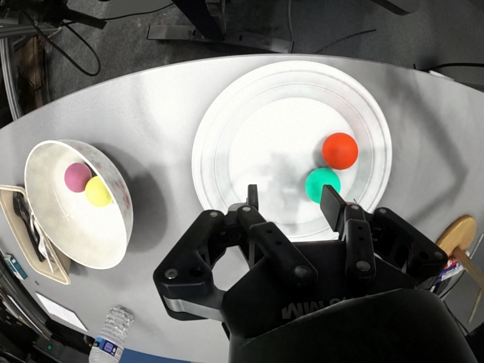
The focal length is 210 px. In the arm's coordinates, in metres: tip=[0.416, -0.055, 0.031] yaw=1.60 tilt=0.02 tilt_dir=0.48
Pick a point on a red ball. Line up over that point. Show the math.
Red ball: at (338, 149)
Spot straight below the gripper: (277, 164)
Gap right in the image ≈ 0.054 m
Gap up in the image ≈ 0.028 m
Image right, in the arm's axes = (cos(yaw), sin(yaw)) = (cos(1.60), sin(1.60)) = (-0.029, 1.000)
Image up, in the arm's axes = (-sin(yaw), cos(yaw)) = (-1.000, -0.029)
Move = gap right · image right + gap up · image up = 0.054 · (-0.029, 1.000) + 0.028 · (-1.000, -0.029) = (-0.030, 0.053) m
Goal = tip + move = (0.416, -0.055) + (-0.030, 0.053) = (0.386, -0.002) m
Distance to move = √((-0.030)² + 0.053²) = 0.061 m
Already lined up (within 0.02 m)? 0.061 ≥ 0.02, so no
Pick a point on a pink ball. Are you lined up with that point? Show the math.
Pink ball: at (79, 171)
Spot straight below the gripper: (277, 164)
Gap right in the image ≈ -0.241 m
Gap up in the image ≈ 0.007 m (measured parallel to the ground, though from here the point appears below the landing spot)
Image right, in the arm's axes = (cos(yaw), sin(yaw)) = (cos(1.60), sin(1.60)) = (-0.029, 1.000)
Image up, in the arm's axes = (-sin(yaw), cos(yaw)) = (-1.000, -0.029)
Move = gap right · image right + gap up · image up = -0.241 · (-0.029, 1.000) + 0.007 · (-1.000, -0.029) = (0.000, -0.241) m
Goal = tip + move = (0.416, -0.055) + (0.000, -0.241) = (0.416, -0.296) m
Distance to move = √(0.000² + (-0.241)²) = 0.241 m
Lined up (within 0.02 m)? 0.241 ≥ 0.02, so no
